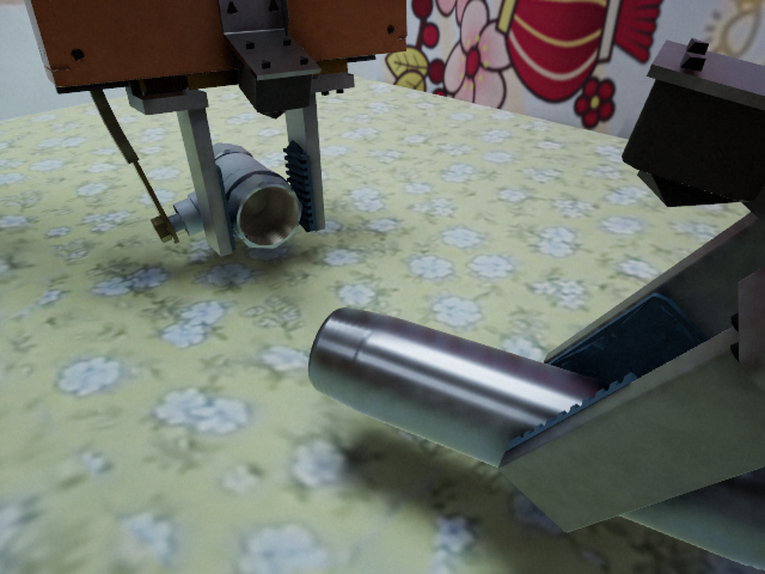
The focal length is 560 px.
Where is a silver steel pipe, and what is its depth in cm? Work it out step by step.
Position in the image: (359, 360)
Endpoints: (436, 443), (469, 339)
Size in the image = √((469 − 436)² + (443 − 339)²) = 109 px
Physical size ≈ 3.1 cm
Distance from the camera = focal length × physical size ÷ size in the image = 560 × 3.1 ÷ 109 = 15.9 cm
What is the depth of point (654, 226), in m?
0.35
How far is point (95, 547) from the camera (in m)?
0.17
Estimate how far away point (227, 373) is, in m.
0.24
